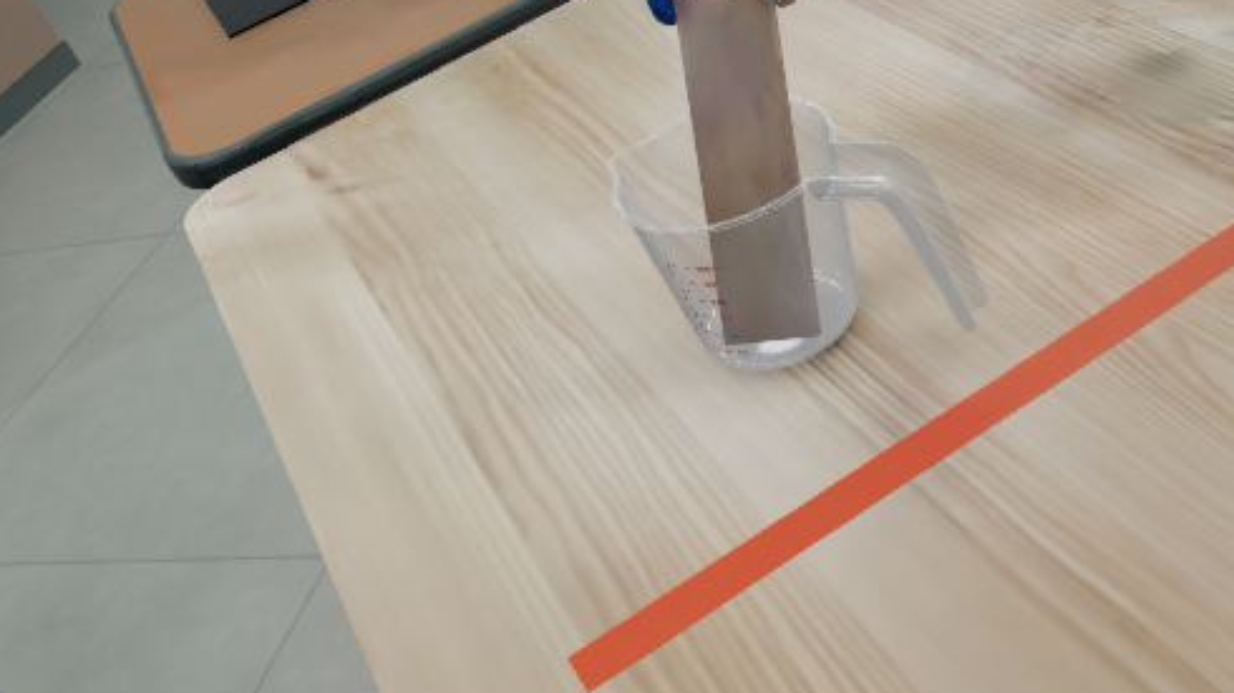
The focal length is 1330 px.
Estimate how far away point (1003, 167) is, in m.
0.63
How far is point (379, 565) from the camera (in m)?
0.54
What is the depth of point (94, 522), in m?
1.91
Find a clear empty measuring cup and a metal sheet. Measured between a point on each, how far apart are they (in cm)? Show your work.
Clear empty measuring cup: pixel (769, 283), depth ≈ 52.5 cm
Metal sheet: pixel (766, 162), depth ≈ 55.6 cm
Difference across the image ≈ 5.2 cm
Depth difference = 55.6 - 52.5 = 3.1 cm
Total distance = √(difference across the image² + depth difference²) = √(5.2² + 3.1²) = 6.1 cm
